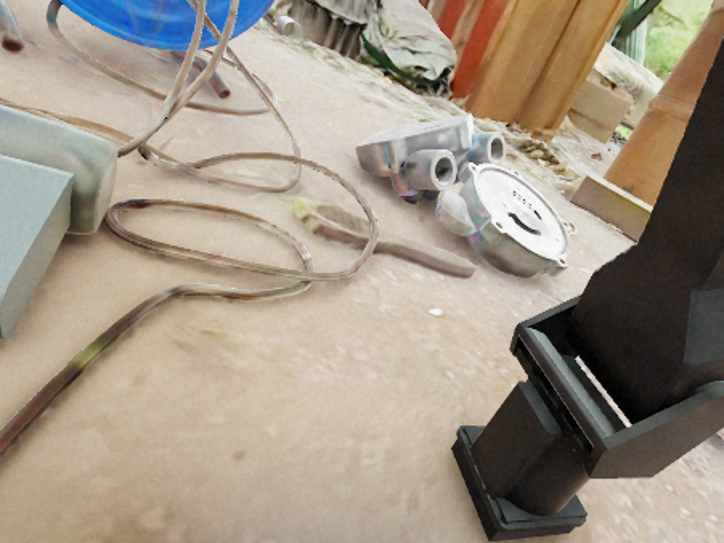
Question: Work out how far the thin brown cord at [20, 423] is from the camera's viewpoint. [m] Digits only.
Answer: 0.211

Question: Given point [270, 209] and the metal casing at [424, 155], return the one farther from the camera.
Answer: metal casing at [424, 155]

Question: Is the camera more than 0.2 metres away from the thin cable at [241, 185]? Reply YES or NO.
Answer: YES

